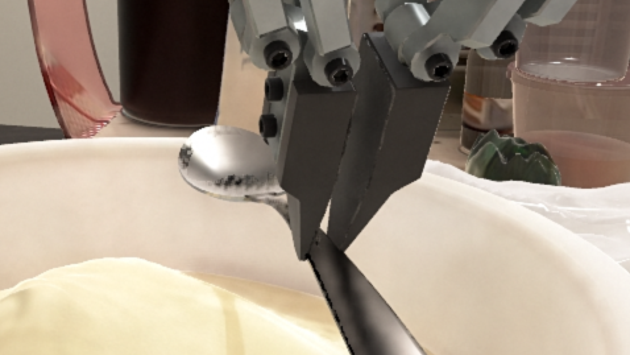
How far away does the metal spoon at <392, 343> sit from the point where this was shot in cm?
19.0
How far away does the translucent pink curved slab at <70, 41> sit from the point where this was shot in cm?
177.0
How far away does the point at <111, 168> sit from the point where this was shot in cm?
34.1
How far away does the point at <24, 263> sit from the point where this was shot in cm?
33.4
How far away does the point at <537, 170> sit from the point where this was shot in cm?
66.0
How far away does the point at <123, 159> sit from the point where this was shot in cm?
34.2
